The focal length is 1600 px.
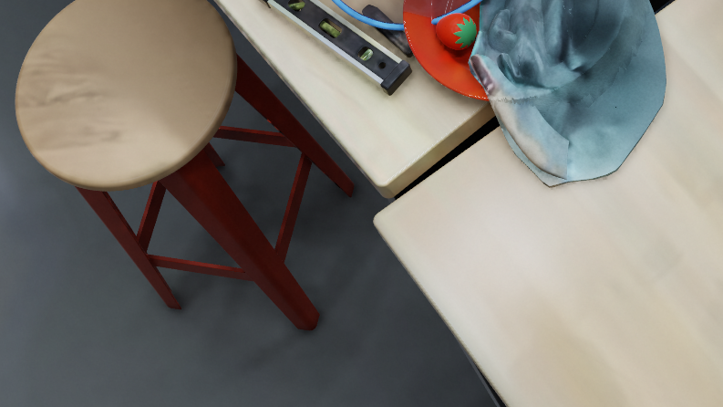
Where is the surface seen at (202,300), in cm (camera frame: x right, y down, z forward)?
(-29.1, 17.8, 293.4)

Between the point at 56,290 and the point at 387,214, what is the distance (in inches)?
55.16

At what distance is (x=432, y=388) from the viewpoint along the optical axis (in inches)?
108.44

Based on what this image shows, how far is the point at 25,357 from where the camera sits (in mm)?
2978

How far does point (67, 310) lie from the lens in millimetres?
2997

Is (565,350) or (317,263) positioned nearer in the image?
(565,350)

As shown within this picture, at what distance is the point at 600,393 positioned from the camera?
5.349ft

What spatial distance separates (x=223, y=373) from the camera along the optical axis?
286.3cm

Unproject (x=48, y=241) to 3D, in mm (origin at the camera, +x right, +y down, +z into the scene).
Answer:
(-601, 73, 3070)

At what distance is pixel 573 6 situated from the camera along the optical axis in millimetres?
1787

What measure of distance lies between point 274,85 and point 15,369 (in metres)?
0.726

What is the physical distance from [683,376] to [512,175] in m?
0.291

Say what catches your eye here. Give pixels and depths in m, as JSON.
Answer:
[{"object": "black spirit level", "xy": [364, 46], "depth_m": 1.839}, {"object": "teal cloth", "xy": [543, 38], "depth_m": 1.776}]

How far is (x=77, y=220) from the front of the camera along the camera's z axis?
3.073 metres

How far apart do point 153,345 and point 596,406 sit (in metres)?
1.436

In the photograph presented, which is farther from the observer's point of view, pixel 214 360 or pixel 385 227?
pixel 214 360

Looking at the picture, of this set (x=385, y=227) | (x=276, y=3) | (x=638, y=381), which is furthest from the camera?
(x=276, y=3)

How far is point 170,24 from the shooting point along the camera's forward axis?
7.777 ft
